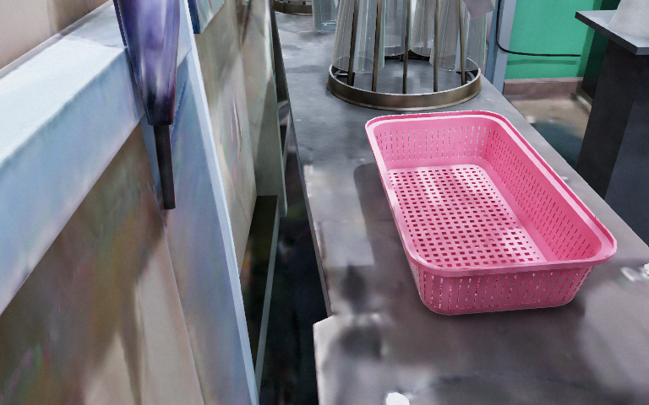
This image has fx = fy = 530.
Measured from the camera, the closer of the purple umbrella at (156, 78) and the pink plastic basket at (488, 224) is the purple umbrella.
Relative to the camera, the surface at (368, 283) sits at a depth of 396 millimetres.
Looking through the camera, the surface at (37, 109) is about 247 millimetres away.
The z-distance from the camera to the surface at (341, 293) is 389 millimetres.
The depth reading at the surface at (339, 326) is 361 millimetres.
